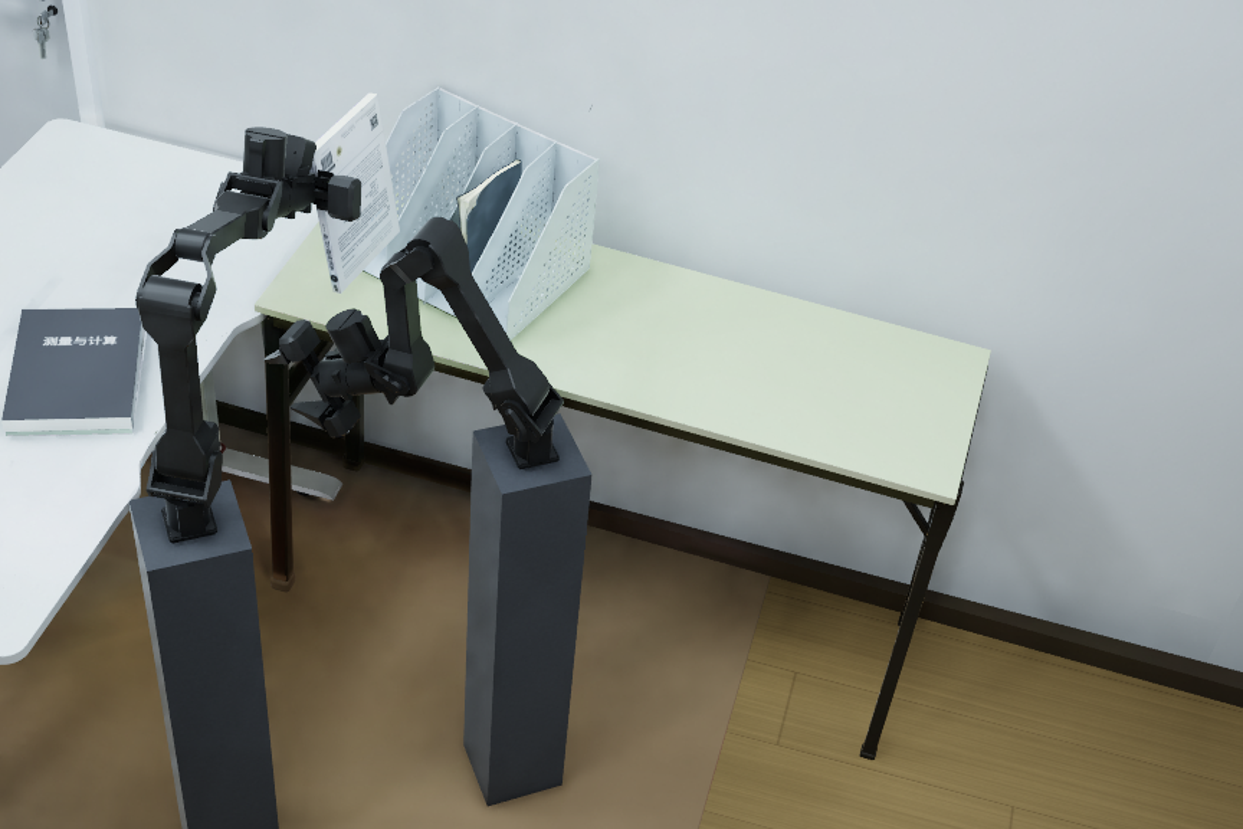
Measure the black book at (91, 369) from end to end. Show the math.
Physical size ~ 18.7 cm
Edge pixels: (11, 369), (139, 369)
Apparent size = 139 - 11 = 128 px
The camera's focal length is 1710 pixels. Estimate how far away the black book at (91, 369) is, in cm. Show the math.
Depth = focal length * physical size / apparent size = 1710 * 18.7 / 128 = 249.8 cm
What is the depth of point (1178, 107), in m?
2.655
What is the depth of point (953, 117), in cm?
276.0
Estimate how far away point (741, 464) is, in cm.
336.4
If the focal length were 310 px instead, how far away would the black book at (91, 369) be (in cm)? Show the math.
Depth = focal length * physical size / apparent size = 310 * 18.7 / 128 = 45.3 cm
